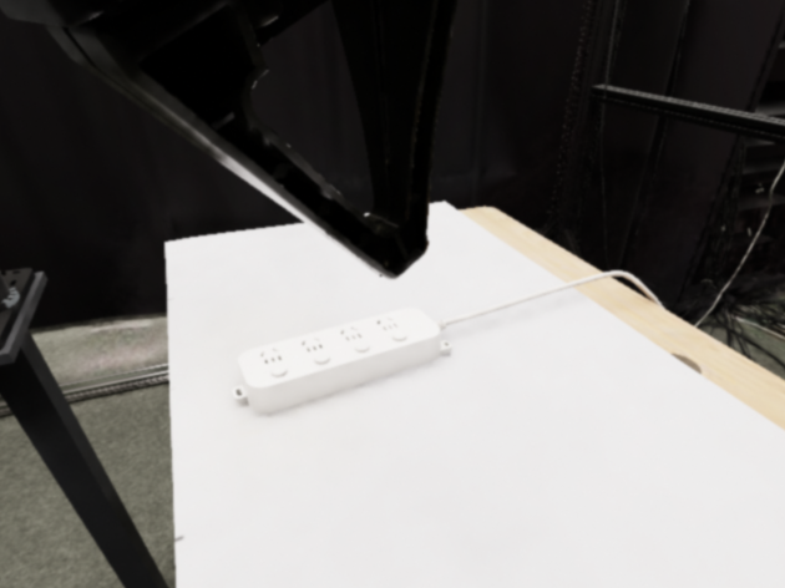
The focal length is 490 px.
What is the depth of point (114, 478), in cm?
124.0
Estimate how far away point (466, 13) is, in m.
1.522
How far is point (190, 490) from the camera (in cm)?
38.1
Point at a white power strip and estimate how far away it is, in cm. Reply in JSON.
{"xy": [305, 365], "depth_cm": 46.1}
